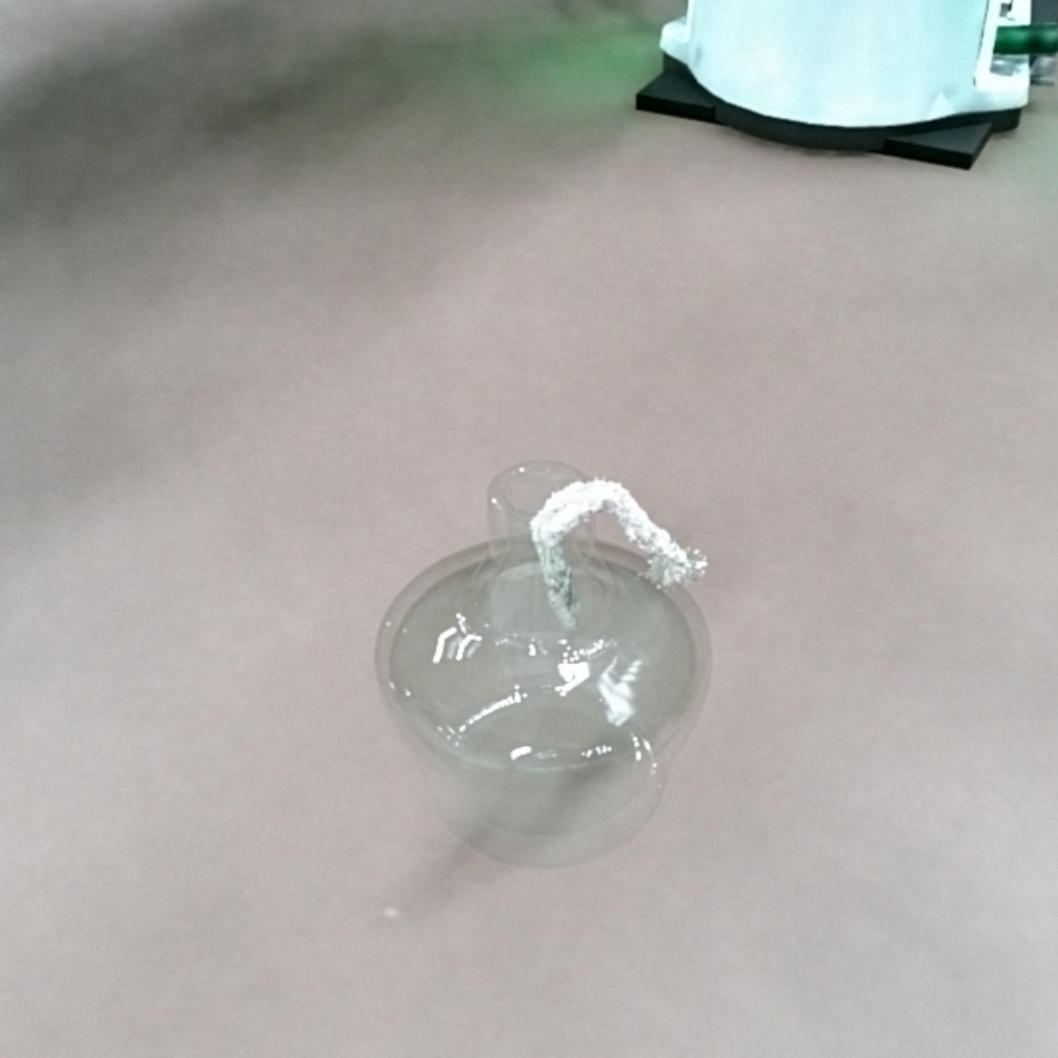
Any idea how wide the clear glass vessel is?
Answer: I'd estimate 7.5 centimeters.
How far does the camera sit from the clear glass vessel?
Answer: That's 30.5 centimeters.
